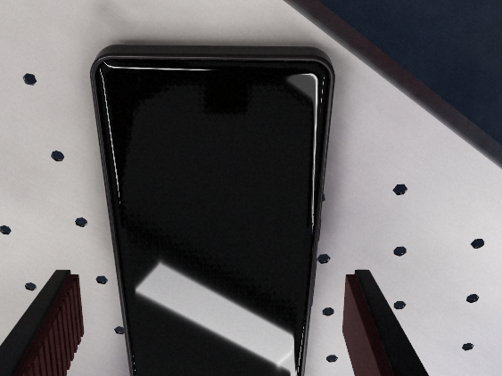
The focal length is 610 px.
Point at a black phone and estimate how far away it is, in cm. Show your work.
Pixel: (218, 177)
Endpoints: (108, 209), (321, 209)
Apparent span = 321 - 108 = 213 px
Actual span ~ 7.1 cm
Depth = focal length * actual span / apparent span = 610 * 7.1 / 213 = 20.3 cm
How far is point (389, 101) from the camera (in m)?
0.191
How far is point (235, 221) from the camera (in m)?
0.204
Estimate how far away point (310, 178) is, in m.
0.194
